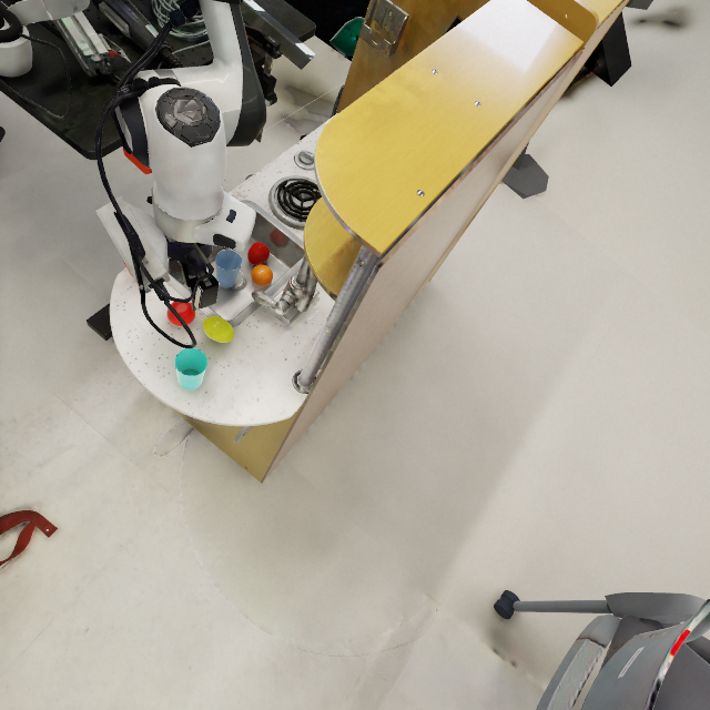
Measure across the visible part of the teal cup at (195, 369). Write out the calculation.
Physical size ≈ 4.7 cm
Opposite edges: (176, 369), (206, 369)
Size in pixels = 206 - 176 = 30 px
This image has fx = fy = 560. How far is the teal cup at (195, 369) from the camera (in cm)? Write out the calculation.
Distance from the camera = focal length · physical size / size in pixels = 560 · 4.7 / 30 = 87.7 cm
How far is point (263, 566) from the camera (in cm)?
134.9
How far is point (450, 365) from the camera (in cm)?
176.6
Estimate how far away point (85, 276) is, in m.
1.552
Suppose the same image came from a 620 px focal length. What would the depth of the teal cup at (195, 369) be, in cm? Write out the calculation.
Distance from the camera = focal length · physical size / size in pixels = 620 · 4.7 / 30 = 97.1 cm
